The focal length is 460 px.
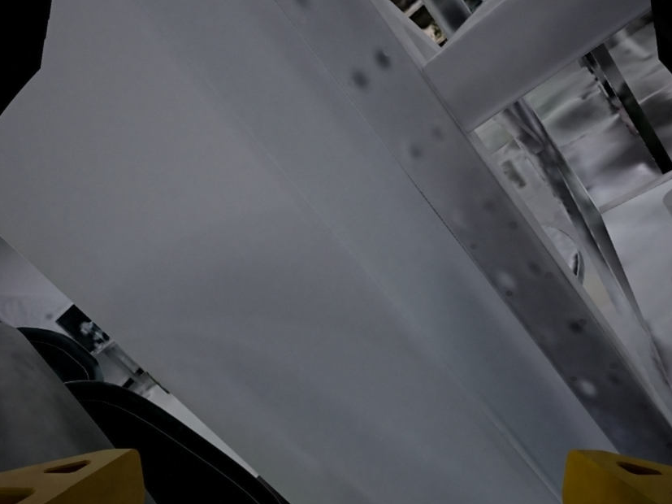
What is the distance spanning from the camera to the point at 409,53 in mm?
295

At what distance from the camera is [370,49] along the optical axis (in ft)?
0.971

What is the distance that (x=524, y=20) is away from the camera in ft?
0.865

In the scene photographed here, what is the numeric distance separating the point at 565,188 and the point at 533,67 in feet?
1.892

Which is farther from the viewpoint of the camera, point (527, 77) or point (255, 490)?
point (255, 490)

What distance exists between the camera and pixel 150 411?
2.349 feet

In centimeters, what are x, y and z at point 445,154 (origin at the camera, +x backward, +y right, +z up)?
(-31.4, 7.6, 6.7)

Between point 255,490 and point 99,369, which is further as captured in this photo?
point 255,490

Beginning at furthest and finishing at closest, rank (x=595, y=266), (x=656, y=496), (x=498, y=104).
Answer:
1. (x=595, y=266)
2. (x=498, y=104)
3. (x=656, y=496)

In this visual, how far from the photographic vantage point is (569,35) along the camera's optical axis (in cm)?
26.0

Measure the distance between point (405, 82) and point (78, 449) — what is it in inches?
10.38

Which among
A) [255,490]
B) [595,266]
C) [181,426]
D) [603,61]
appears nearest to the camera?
[595,266]

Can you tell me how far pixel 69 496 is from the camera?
7.4 cm

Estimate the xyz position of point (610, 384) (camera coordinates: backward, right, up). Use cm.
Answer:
(-36.5, 22.3, -10.7)

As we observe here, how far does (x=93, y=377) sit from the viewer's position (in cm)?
76.9

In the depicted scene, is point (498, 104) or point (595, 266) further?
point (595, 266)

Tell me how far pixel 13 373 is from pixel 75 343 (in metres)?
0.645

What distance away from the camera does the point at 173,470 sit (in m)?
0.822

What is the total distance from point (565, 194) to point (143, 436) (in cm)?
80.6

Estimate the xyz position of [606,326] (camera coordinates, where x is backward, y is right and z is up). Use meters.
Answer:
(-0.362, 0.218, -0.060)

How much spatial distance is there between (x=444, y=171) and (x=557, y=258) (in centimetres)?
11.2

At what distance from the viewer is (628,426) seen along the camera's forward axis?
38.0 centimetres

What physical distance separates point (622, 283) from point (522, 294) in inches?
26.79
